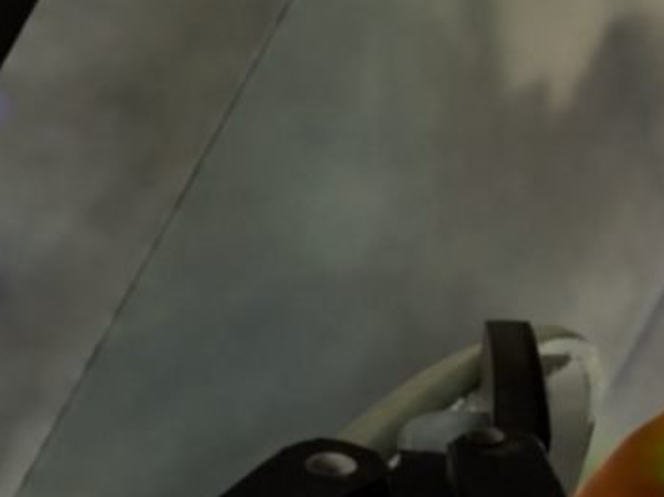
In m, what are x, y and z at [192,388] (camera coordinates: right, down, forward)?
(-0.017, 0.017, 0.133)

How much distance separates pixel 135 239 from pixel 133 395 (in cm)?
1.9

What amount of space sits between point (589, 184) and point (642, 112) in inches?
0.87

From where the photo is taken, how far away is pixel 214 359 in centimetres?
13.4

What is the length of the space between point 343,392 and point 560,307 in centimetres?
10.8

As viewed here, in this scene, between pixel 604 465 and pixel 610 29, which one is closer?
pixel 604 465

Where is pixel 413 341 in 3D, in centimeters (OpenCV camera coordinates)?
(1.4, 1.6, 18.9)

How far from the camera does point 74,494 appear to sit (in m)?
0.122

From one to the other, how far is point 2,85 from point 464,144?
7.1cm

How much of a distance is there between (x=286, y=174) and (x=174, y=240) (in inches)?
0.73

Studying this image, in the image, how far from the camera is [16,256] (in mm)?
118

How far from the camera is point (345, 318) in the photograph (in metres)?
0.161

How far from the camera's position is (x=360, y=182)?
0.145m

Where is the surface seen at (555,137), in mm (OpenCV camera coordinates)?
(41, -21, 203)

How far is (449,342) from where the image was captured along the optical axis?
0.206 m

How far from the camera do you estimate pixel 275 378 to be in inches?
5.93

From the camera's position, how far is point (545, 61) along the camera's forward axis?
0.182m

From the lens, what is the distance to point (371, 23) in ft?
0.424
